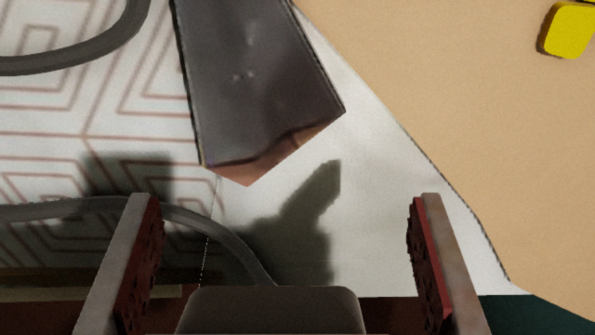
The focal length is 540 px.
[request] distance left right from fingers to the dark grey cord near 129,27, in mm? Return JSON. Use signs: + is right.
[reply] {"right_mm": -48}
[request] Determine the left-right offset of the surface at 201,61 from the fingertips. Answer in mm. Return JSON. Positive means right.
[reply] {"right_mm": -28}
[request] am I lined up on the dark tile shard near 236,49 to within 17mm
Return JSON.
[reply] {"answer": false}
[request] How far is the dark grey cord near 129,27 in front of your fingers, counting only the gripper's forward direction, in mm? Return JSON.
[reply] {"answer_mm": 41}
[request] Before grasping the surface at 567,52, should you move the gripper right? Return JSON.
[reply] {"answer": true}
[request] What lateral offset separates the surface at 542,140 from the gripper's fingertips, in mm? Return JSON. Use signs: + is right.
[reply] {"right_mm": 100}
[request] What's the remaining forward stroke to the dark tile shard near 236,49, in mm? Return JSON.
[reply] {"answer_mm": 44}
